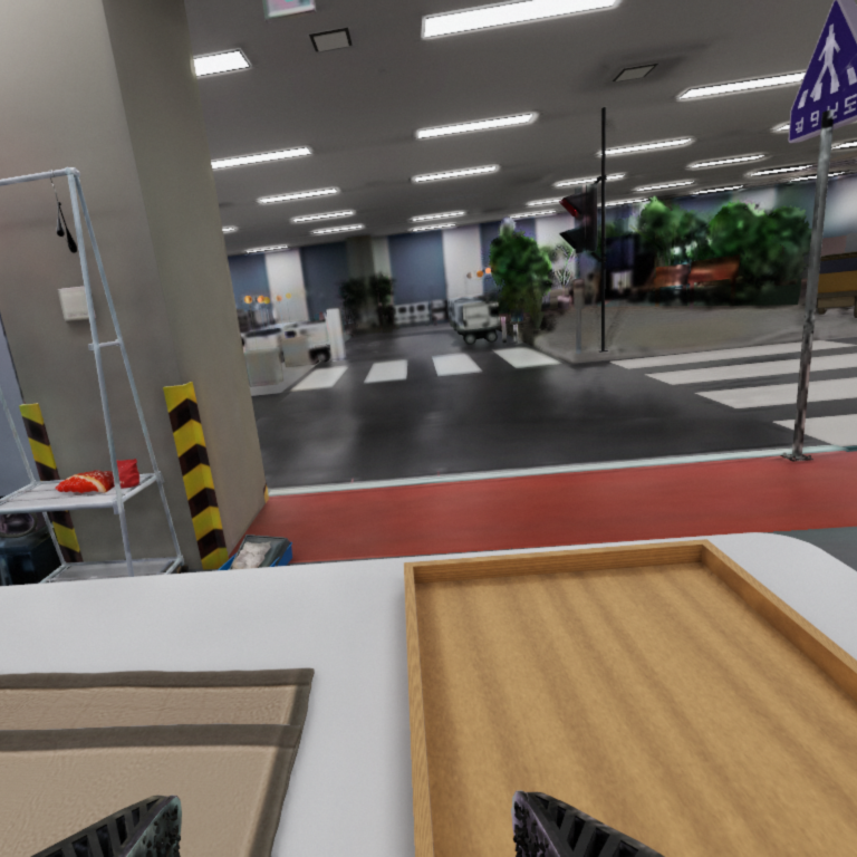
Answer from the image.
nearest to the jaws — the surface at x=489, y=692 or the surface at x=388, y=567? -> the surface at x=489, y=692
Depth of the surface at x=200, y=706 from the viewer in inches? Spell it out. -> fourteen inches
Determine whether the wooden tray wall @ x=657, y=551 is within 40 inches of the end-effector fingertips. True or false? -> true
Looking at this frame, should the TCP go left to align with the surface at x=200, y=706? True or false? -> true
